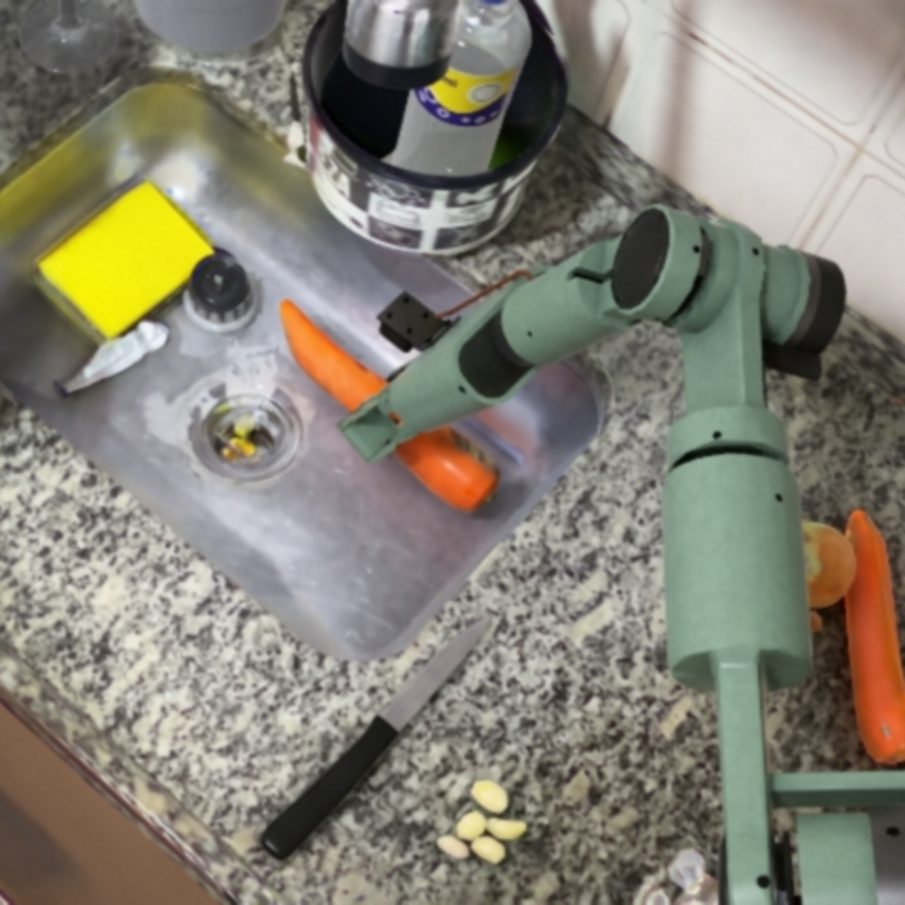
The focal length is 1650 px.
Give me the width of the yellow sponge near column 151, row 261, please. roughly 11.0 cm
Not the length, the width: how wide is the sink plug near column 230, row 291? roughly 5.1 cm
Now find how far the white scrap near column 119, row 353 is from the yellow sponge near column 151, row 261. roughly 7.2 cm
